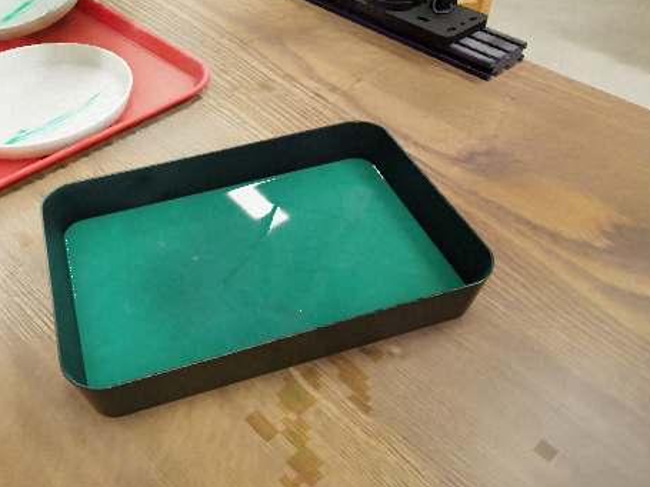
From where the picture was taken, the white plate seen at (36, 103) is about 58 cm away.
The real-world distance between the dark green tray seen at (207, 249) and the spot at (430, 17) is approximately 38 cm.
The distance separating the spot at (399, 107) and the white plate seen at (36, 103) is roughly 35 cm.
